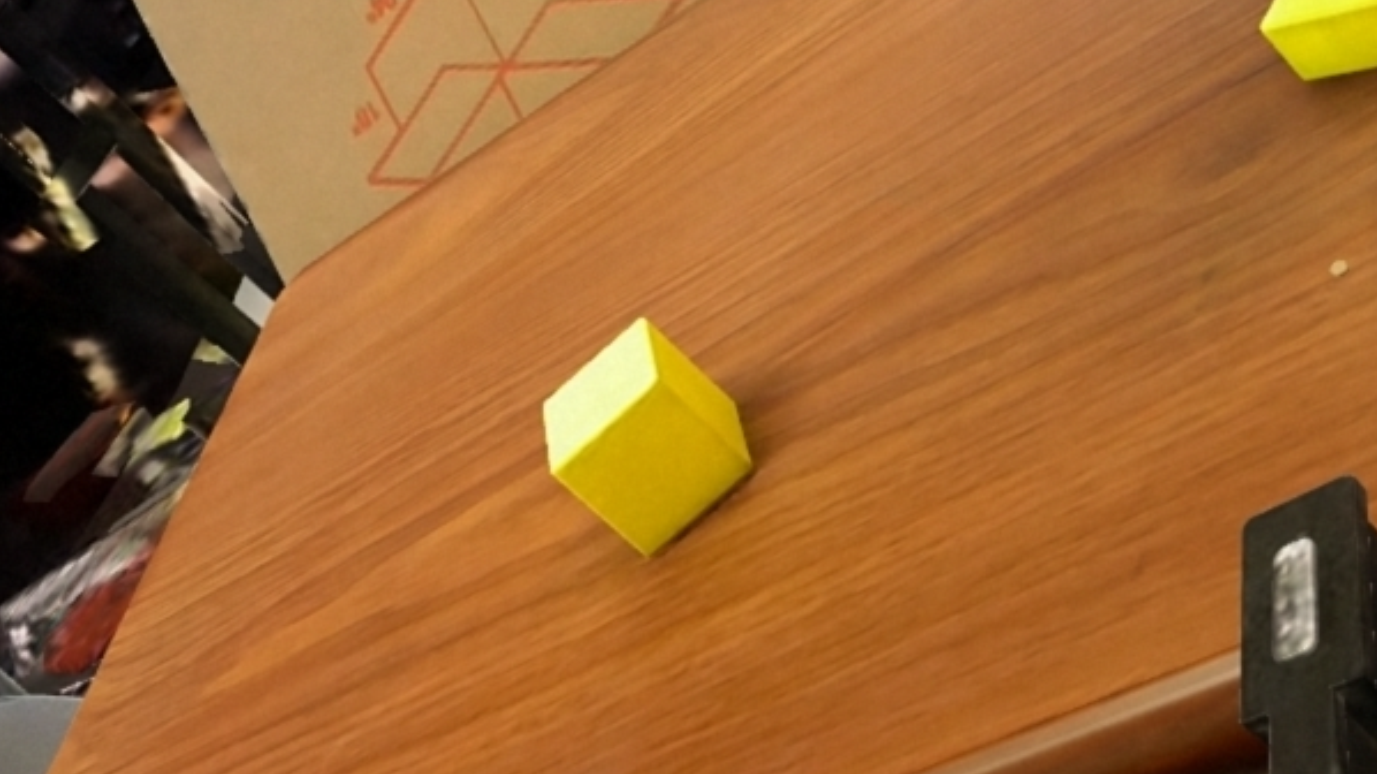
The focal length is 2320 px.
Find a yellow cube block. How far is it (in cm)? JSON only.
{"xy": [634, 450], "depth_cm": 45.9}
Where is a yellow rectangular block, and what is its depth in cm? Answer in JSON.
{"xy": [1371, 3], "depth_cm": 38.9}
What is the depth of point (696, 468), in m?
0.463
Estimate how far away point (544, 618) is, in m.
0.488
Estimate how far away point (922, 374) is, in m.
0.445
